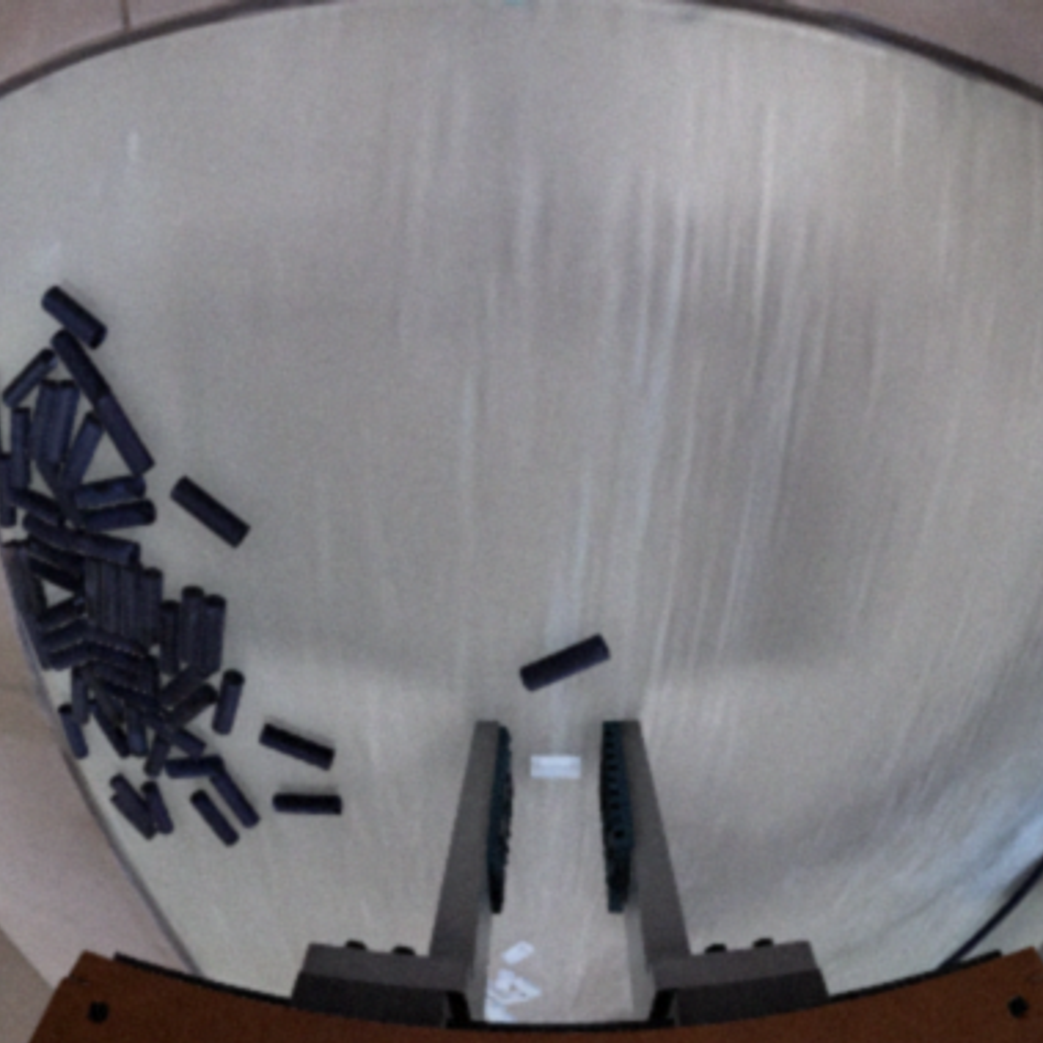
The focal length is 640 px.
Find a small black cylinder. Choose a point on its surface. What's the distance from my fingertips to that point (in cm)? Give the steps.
Where the fingertips would meet: pixel (557, 757), depth: about 15.4 cm
Small black cylinder: pixel (579, 653), depth: about 14.1 cm
Forward = object depth - fingertip depth = 14.1 - 15.4 = -1.3 cm
Right of the fingertips: about 0.5 cm
Down from the fingertips: about -3.0 cm
Distance = sqrt(forward^2 + right^2 + down^2) = sqrt((-1.3)^2 + 0.5^2 + (-3.0)^2) = 3.3 cm
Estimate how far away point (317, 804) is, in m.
0.162
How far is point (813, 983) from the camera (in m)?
0.074
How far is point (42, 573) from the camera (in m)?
0.135
